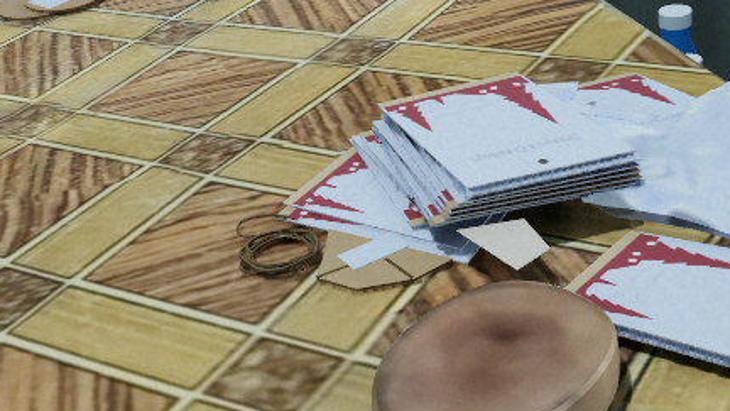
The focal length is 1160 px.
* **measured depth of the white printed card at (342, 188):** 485 mm
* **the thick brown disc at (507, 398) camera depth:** 325 mm
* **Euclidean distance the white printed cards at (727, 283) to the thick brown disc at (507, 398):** 100 mm
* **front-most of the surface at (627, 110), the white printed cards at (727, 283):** the white printed cards at (727, 283)
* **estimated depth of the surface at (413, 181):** 457 mm
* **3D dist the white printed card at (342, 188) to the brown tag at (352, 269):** 65 mm
